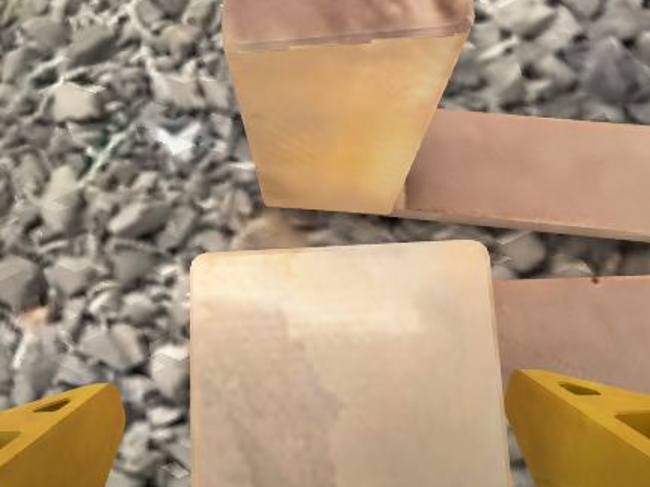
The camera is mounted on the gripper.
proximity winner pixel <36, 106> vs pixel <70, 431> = pixel <70, 431>
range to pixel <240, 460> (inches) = 2.6
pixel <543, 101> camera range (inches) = 7.4
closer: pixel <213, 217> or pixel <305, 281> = pixel <305, 281>
